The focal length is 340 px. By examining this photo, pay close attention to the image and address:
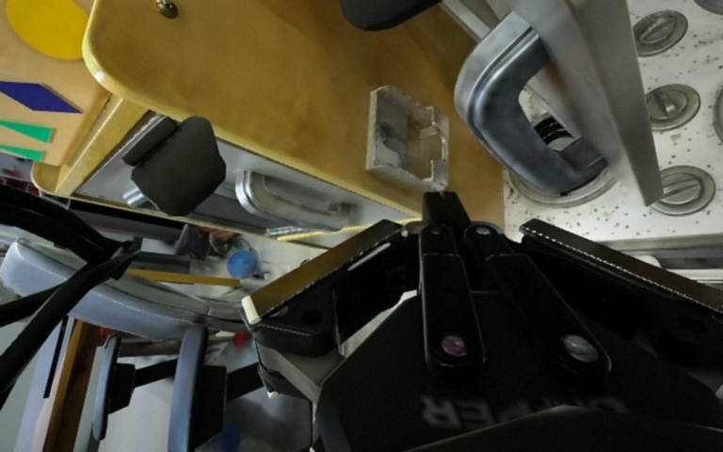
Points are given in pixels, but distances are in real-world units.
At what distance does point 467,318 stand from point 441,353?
0.012 meters

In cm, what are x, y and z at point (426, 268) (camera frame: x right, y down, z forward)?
(1.8, 1.2, 9.7)

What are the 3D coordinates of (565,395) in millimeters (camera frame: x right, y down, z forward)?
(41, 34, 68)

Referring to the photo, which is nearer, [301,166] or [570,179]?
[570,179]

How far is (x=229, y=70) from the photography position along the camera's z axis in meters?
0.191

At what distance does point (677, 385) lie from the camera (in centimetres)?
7.0

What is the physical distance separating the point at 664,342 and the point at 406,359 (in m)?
0.063

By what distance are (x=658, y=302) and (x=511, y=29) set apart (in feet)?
0.277

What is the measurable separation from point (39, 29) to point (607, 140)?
0.853ft

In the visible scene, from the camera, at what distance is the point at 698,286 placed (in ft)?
0.296

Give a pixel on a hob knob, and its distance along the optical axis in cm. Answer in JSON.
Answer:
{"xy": [675, 184], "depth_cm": 34.2}

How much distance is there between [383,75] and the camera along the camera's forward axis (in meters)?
0.299

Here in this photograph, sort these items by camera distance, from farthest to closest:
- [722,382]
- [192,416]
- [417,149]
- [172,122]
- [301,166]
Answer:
[192,416]
[417,149]
[301,166]
[722,382]
[172,122]

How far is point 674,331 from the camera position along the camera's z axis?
0.080m

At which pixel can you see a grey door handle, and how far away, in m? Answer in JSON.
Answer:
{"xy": [565, 40], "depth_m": 0.080}

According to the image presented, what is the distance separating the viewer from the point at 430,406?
0.067 meters

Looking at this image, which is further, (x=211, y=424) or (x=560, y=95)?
(x=211, y=424)

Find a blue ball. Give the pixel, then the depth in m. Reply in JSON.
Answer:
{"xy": [236, 263], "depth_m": 1.843}

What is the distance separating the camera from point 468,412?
0.066m

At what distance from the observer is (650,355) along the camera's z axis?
0.253ft
